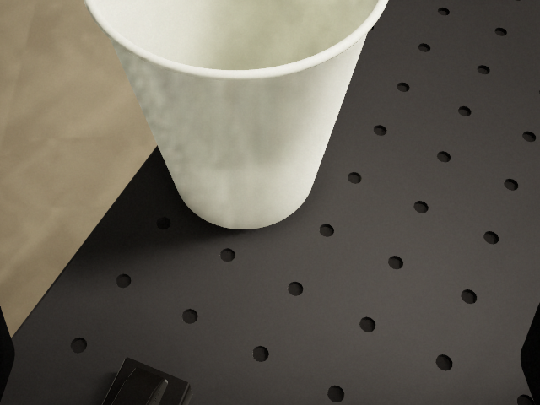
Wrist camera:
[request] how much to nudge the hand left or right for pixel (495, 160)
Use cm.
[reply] 9.9 cm to the right.
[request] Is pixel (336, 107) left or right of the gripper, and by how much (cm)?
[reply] 2.2 cm to the right.
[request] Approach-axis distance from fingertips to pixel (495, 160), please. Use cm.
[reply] 14.5 cm.
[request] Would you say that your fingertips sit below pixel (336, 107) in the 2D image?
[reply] Yes.
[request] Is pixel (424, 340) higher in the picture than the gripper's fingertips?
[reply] No.
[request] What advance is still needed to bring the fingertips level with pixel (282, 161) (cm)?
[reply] 9.2 cm.
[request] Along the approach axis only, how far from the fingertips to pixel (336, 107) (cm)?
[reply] 9.9 cm.
